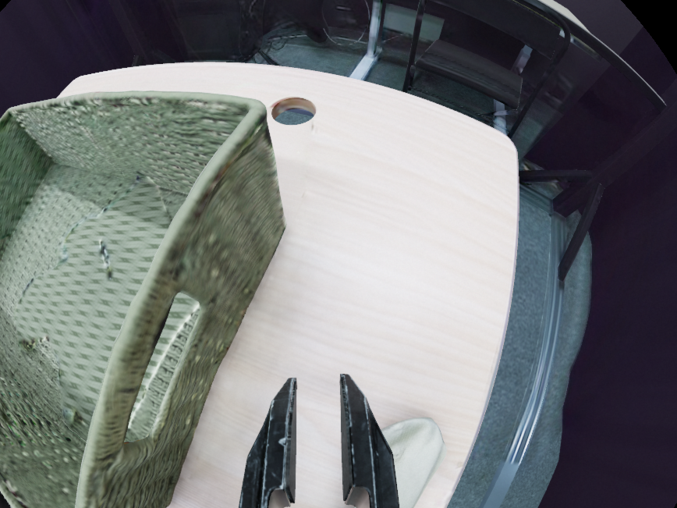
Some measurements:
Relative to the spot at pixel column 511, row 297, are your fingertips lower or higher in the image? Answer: Lower.
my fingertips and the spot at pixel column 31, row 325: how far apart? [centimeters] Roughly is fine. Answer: 32 cm.
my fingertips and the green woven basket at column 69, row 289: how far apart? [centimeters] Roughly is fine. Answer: 26 cm.
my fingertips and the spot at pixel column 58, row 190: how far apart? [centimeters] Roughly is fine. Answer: 38 cm.
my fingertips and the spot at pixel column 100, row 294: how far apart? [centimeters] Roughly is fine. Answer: 22 cm.
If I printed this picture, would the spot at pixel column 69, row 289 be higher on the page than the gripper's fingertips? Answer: Yes.
